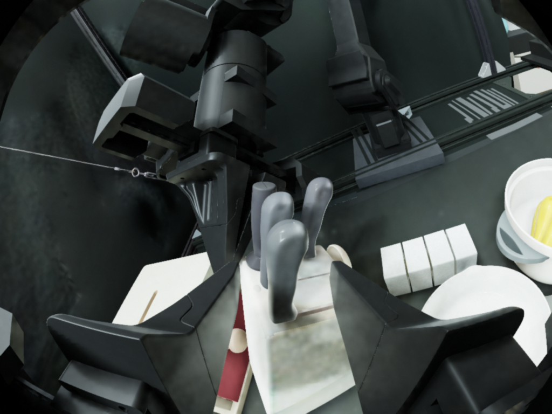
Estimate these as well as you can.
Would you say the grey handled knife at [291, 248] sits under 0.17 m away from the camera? yep
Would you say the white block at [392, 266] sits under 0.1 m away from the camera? nope
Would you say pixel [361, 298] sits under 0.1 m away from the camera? yep
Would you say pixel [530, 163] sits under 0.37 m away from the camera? yep
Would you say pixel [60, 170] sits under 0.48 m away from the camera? yep
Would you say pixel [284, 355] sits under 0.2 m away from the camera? yep
